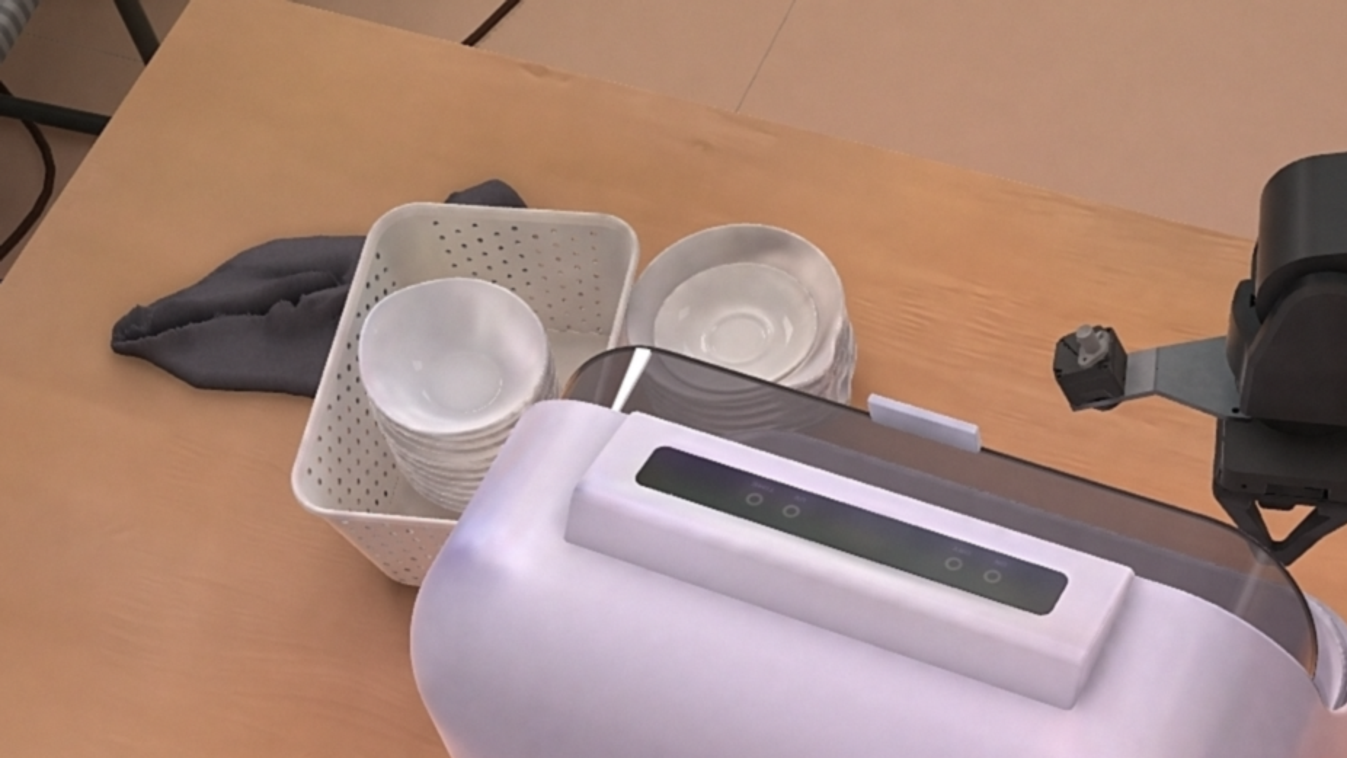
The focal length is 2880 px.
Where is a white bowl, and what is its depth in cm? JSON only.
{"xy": [410, 368], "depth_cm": 148.6}
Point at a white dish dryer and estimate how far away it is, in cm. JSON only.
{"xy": [778, 588], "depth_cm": 114.7}
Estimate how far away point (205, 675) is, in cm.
151.6
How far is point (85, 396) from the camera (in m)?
1.627
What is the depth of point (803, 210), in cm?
162.0
